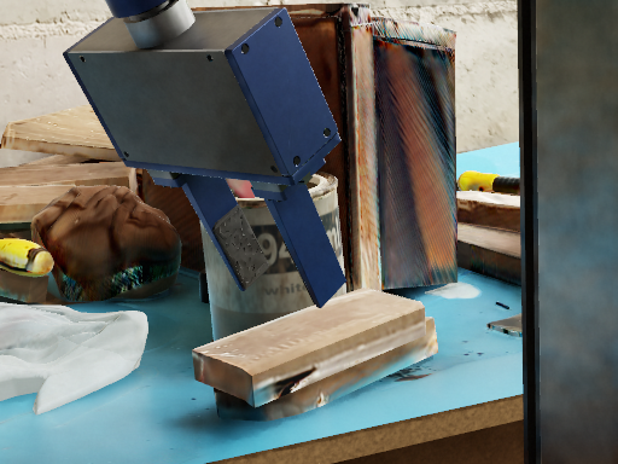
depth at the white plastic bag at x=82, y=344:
77.6 centimetres
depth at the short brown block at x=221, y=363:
66.1 centimetres
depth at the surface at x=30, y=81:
122.6 centimetres
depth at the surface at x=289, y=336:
69.5 centimetres
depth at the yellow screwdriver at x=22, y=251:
93.6 centimetres
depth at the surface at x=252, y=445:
62.9 centimetres
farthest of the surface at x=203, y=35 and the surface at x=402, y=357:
the surface at x=402, y=357
